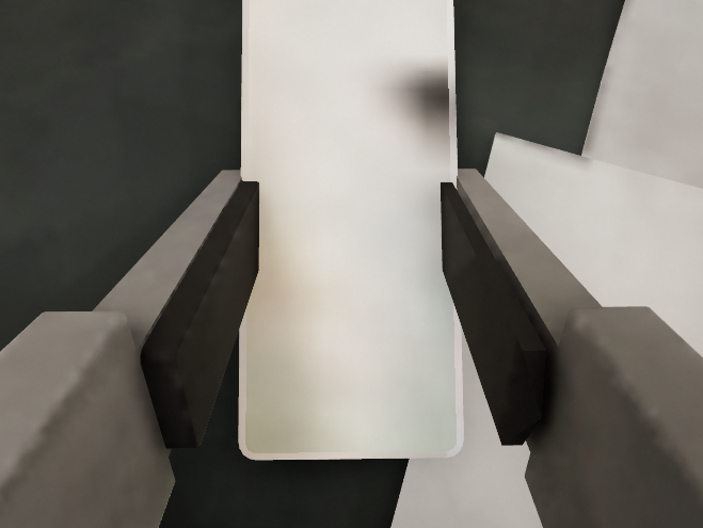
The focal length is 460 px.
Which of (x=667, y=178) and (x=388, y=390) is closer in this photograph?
(x=388, y=390)

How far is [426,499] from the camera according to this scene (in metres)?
0.083

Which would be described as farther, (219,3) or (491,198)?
(219,3)

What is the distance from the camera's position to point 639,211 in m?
0.097

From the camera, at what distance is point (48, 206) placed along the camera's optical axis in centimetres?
10.0

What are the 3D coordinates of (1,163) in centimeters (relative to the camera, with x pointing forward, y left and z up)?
(10.3, 7.8, 2.2)

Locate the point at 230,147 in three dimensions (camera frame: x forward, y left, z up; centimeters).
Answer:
(10.4, 2.7, 2.6)

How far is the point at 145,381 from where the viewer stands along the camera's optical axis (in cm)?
4.1

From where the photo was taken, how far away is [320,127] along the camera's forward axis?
7.5 centimetres

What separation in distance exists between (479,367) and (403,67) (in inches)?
1.98

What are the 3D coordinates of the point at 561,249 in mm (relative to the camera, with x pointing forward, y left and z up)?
(95, -44, 3)

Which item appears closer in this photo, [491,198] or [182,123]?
[491,198]

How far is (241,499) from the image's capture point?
84mm

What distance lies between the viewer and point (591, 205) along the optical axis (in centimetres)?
9.8

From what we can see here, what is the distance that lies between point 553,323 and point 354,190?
0.136 ft

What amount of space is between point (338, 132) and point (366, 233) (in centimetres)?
1.7

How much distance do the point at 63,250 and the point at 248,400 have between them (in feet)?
0.183

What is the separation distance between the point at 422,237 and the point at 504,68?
0.060m

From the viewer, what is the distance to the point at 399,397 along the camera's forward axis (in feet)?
0.240

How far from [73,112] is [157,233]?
3.7cm

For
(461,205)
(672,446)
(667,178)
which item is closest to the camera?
(672,446)

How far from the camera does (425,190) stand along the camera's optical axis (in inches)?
2.94

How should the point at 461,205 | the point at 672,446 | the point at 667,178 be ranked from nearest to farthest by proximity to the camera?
the point at 672,446
the point at 461,205
the point at 667,178
